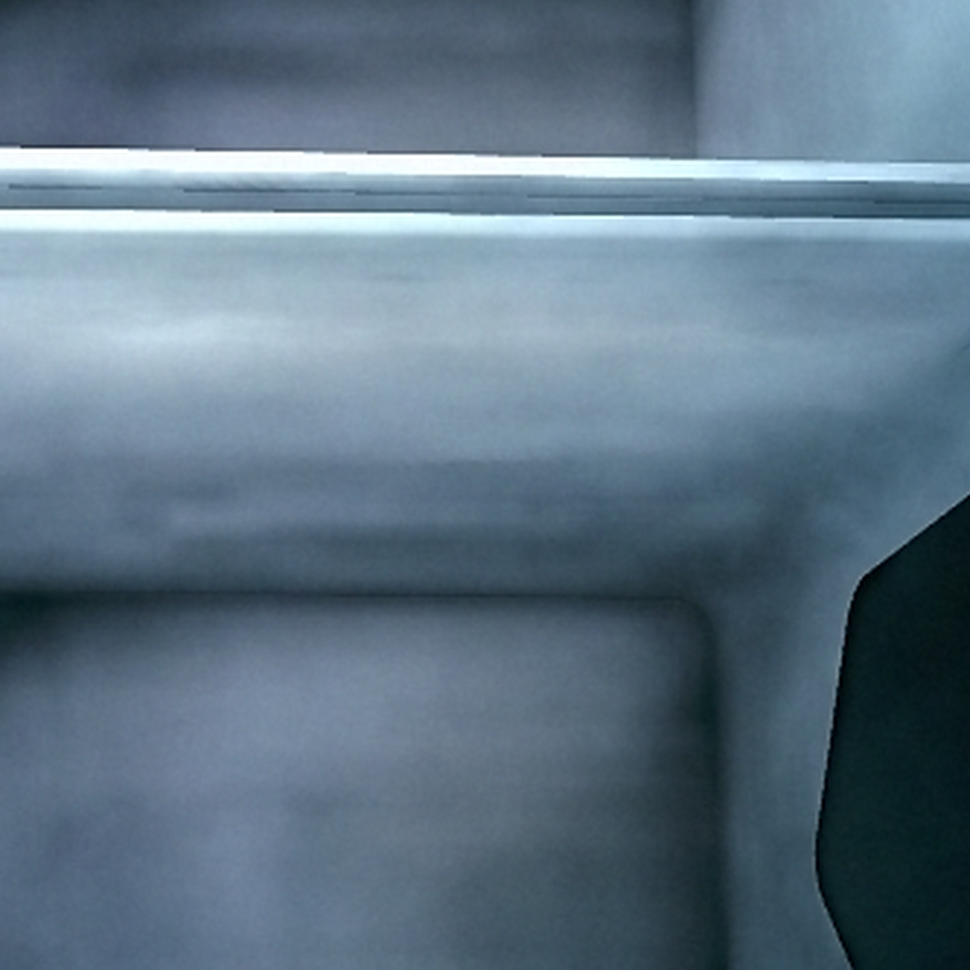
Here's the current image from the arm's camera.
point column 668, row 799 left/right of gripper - right
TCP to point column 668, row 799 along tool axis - 93 mm
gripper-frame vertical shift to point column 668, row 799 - down: 68 mm
